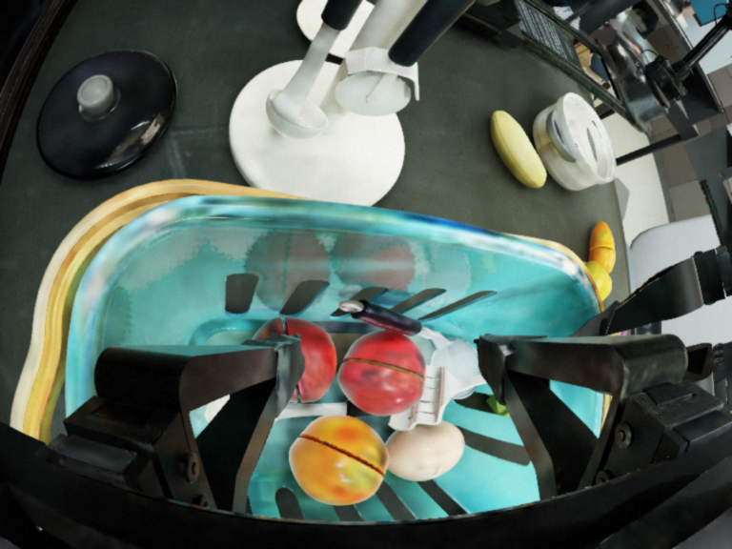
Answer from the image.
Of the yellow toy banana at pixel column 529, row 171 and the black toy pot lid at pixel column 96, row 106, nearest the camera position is the black toy pot lid.
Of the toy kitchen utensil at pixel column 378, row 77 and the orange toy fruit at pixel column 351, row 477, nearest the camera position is the toy kitchen utensil.
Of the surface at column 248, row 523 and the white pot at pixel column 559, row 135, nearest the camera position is the surface at column 248, row 523.
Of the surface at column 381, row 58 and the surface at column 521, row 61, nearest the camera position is the surface at column 381, row 58.
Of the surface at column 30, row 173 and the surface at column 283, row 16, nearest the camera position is the surface at column 30, row 173.
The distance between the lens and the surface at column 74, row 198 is 17cm.
